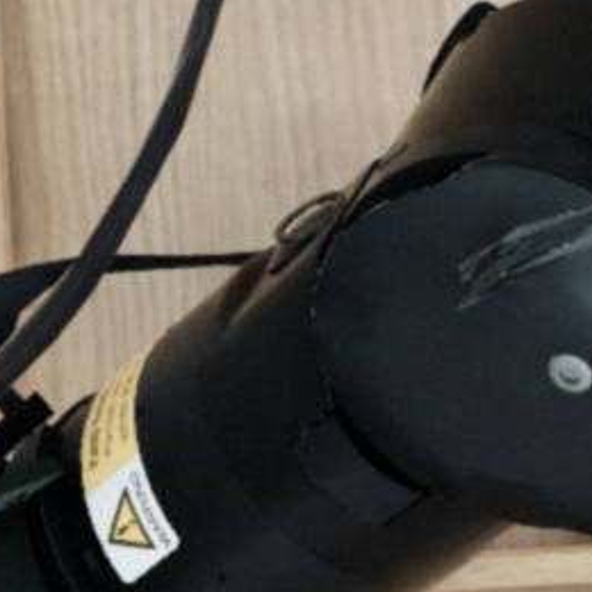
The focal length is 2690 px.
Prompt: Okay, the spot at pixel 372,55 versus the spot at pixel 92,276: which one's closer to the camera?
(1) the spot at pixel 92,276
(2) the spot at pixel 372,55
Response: (1) the spot at pixel 92,276

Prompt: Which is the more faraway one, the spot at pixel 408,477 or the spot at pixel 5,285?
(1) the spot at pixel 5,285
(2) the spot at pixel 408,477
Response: (1) the spot at pixel 5,285

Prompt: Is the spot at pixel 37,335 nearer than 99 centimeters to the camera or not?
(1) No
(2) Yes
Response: (2) Yes

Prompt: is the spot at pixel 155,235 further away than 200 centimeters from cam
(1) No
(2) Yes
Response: (1) No

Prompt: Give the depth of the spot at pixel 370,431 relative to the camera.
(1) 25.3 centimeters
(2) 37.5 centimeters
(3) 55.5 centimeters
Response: (2) 37.5 centimeters

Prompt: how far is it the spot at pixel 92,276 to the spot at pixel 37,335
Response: 1.7 centimeters.

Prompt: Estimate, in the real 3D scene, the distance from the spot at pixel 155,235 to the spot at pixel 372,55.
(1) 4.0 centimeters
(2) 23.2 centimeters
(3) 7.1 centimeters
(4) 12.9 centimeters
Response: (3) 7.1 centimeters

